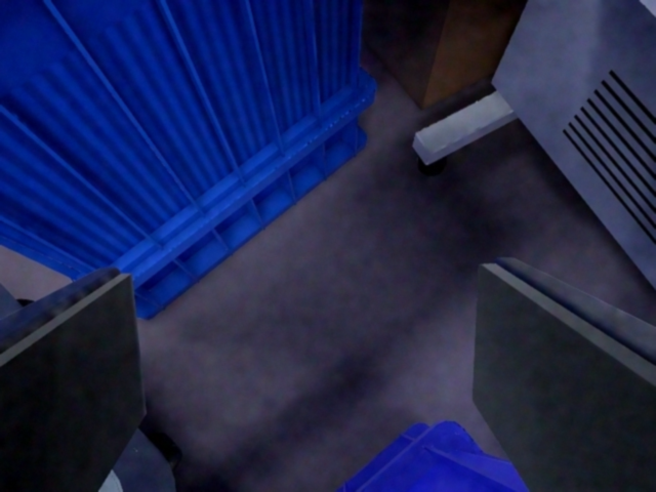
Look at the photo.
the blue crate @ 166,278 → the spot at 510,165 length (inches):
26.9
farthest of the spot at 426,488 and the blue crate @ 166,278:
blue crate @ 166,278
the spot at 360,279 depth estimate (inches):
34.7
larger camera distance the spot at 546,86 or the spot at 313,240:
spot at 313,240
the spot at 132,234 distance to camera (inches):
26.4
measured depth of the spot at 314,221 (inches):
36.2
